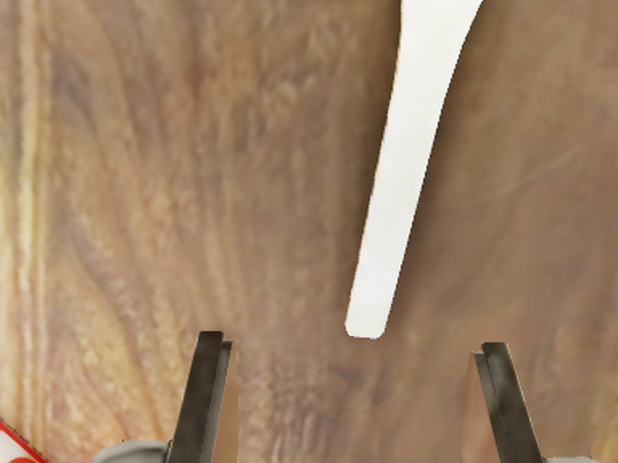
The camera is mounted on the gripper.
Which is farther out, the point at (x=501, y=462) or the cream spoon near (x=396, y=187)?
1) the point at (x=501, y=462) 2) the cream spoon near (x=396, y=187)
2) the cream spoon near (x=396, y=187)

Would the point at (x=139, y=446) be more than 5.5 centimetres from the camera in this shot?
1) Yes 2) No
1) Yes

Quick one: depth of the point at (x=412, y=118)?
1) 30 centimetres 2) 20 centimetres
2) 20 centimetres

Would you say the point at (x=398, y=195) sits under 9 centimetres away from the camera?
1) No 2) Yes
1) No

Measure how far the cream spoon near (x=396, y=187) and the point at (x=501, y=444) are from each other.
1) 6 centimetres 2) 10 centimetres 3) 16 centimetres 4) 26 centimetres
2) 10 centimetres

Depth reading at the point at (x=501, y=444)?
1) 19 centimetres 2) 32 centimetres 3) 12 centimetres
3) 12 centimetres

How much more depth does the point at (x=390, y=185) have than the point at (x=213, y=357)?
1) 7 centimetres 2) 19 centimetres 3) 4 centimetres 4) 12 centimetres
1) 7 centimetres

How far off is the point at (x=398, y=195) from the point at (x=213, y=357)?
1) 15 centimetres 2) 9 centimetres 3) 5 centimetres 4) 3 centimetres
2) 9 centimetres

